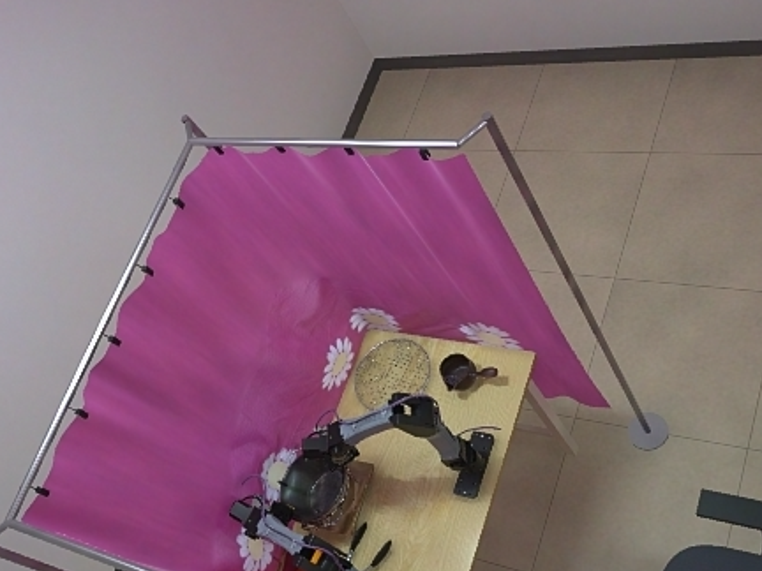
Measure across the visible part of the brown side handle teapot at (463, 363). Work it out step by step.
Physical size: about 10.7 cm
Edges: (458, 352), (474, 384)
Apparent size = sqrt((474 - 458)^2 + (384 - 352)^2) = 36 px
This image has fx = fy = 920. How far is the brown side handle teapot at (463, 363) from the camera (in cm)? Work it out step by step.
Distance = focal length * physical size / apparent size = 920 * 10.7 / 36 = 273.4 cm
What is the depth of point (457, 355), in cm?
280.7
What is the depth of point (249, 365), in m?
2.576
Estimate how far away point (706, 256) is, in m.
3.485
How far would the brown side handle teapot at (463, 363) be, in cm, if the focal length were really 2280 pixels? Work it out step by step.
Distance = focal length * physical size / apparent size = 2280 * 10.7 / 36 = 677.7 cm
